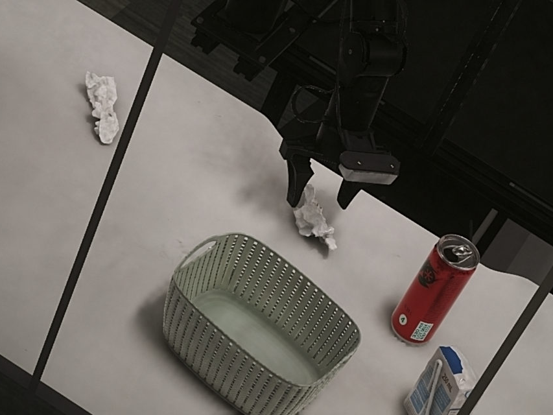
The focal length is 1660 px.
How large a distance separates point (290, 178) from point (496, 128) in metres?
0.462

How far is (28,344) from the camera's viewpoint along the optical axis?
184.5 cm

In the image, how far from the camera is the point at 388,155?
2.019 metres

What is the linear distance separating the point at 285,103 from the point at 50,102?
57.8cm

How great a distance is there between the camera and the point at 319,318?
1943mm

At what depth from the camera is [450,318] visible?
6.929 ft

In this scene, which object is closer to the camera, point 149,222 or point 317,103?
point 149,222

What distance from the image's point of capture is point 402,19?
8.371 feet

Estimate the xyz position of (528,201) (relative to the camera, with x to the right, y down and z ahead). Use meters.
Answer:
(0.356, -0.009, 2.353)

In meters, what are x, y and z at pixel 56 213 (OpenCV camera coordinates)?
(-0.265, 0.007, 2.002)

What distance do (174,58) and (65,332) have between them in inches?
66.47

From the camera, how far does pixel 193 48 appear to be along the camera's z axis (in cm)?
354.7

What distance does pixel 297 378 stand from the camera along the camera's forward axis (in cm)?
194.4

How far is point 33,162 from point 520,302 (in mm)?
658

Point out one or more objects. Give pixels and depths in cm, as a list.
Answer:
- red soda can [411,323]: 202.8 cm
- green basket [221,350]: 183.7 cm
- white waste paper [314,220]: 211.4 cm

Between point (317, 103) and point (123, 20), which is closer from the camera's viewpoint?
point (317, 103)

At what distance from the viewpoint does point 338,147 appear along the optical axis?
2.035 metres

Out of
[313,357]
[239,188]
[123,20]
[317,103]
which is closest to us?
[313,357]
